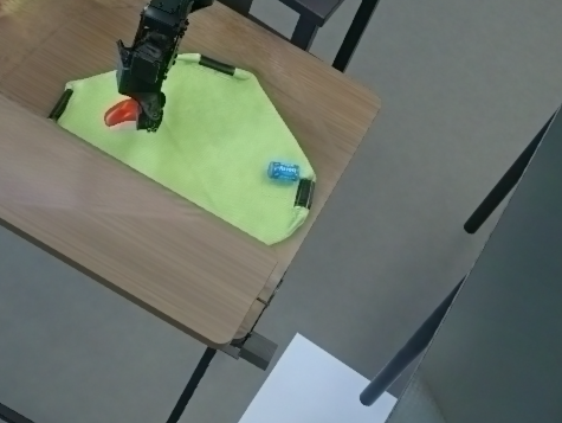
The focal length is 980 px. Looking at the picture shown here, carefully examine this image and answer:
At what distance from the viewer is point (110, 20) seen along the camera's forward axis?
1.282 meters

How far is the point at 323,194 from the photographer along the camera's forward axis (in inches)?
48.29

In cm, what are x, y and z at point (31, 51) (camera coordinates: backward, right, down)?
(-122.4, -30.6, -19.6)

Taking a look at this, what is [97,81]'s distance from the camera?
1.224 m

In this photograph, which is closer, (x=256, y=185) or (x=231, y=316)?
(x=231, y=316)

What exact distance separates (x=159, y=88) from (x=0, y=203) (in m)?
0.222

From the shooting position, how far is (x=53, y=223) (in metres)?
0.968

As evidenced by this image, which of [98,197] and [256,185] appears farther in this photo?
[256,185]

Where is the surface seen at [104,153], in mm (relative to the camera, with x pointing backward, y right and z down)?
(-1024, -182, -60)

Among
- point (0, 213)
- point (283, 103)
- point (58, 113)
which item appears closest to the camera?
point (0, 213)

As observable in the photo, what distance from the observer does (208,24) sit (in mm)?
1323

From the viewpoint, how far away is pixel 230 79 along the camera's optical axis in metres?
1.280

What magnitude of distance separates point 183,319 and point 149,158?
0.965ft

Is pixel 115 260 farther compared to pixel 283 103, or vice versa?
pixel 283 103

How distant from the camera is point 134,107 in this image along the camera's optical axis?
1129 mm

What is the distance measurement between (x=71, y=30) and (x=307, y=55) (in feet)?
1.021

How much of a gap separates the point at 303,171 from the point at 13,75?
0.368 metres

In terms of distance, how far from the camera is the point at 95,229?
3.202 ft

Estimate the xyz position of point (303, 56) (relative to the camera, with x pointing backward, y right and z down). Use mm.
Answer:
(-1338, 31, -210)

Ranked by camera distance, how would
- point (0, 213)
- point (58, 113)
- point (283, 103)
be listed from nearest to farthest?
point (0, 213), point (58, 113), point (283, 103)

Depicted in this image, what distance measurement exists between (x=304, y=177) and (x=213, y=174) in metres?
0.114

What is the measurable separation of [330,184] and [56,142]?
36.8cm

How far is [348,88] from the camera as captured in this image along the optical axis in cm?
132.9
